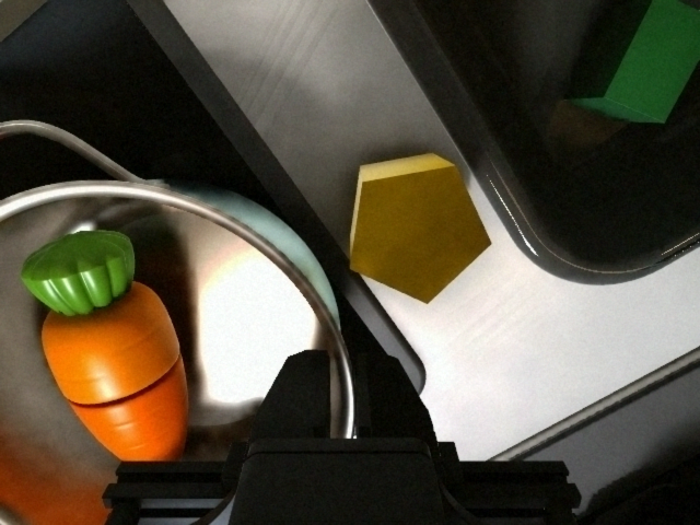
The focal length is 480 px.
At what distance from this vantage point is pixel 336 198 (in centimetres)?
17.0

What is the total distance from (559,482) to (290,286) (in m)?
0.104

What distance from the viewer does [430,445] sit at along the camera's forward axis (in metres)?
0.101

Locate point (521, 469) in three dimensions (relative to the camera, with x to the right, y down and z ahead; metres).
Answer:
(0.038, 0.045, 0.106)

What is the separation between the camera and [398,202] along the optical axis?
5.11 inches

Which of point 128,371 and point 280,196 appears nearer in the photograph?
point 128,371

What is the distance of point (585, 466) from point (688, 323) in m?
0.206

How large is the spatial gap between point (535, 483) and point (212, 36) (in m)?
0.154

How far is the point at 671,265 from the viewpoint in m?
0.177

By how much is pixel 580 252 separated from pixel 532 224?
0.023 meters

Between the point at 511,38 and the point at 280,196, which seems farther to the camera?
the point at 511,38

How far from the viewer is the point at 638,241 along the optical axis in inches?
7.02

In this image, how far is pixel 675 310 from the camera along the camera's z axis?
0.596ft

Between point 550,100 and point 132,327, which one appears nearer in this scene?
point 132,327

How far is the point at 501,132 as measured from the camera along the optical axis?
211 millimetres

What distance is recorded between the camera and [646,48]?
0.174m

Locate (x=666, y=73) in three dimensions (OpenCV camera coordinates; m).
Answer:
(0.116, -0.069, 0.176)
